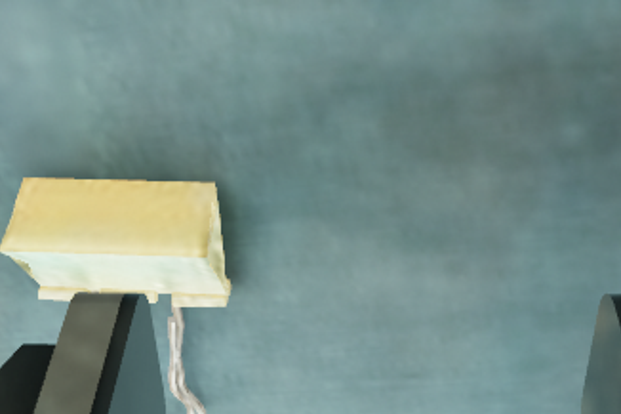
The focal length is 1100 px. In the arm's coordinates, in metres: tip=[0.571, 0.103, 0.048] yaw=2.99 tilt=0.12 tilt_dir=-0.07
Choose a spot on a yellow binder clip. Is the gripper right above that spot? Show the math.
Yellow binder clip: pixel (44, 237)
Going straight down, the gripper lands at: (420, 86)
Offset right in the picture ≈ -0.059 m
Offset up in the picture ≈ -0.025 m
Picture right, in the arm's axes = (cos(yaw), sin(yaw)) = (cos(2.99), sin(2.99)) = (-0.989, 0.151)
Picture up, in the arm's axes = (-sin(yaw), cos(yaw)) = (-0.151, -0.989)
Move = offset right × picture right + offset up × picture up = -0.059 × (-0.989, 0.151) + (-0.025) × (-0.151, -0.989) = (0.062, 0.016) m
New position = tip + move = (0.571, 0.103) + (0.062, 0.016) = (0.633, 0.119) m
Length of the move = √(0.062² + 0.016²) = 0.064 m
Lined up (within 0.02 m)? 0.064 ≥ 0.02, so no
